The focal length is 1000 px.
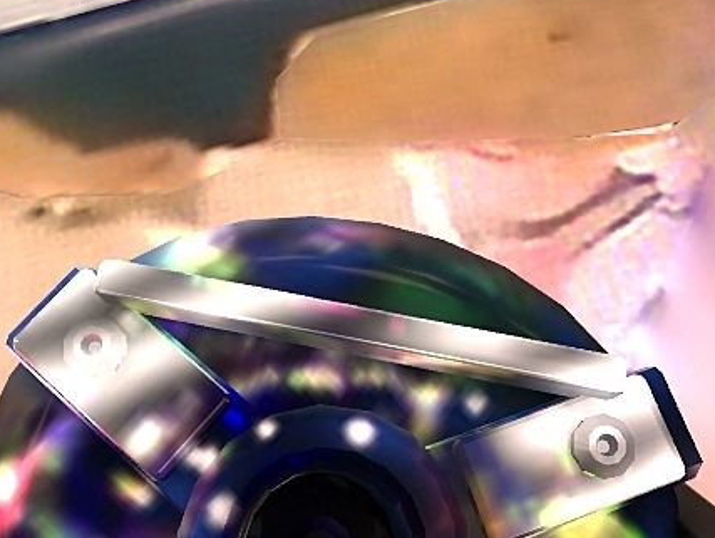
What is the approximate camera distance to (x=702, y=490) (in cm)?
17.7

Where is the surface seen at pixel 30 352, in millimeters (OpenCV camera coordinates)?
(-27, 7, 83)

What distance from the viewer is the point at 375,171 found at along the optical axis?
0.627 feet

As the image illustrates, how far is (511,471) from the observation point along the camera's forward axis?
0.269ft

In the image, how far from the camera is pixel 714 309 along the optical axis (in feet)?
0.609

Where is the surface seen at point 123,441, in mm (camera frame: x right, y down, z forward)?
(-19, 14, 82)

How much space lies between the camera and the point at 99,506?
0.279 ft

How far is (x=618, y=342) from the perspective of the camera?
18.3cm

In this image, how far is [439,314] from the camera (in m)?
0.090

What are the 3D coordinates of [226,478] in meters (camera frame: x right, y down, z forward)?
(-0.010, 0.016, 0.080)

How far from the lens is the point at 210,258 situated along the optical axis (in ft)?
0.307

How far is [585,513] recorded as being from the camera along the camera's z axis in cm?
8.2
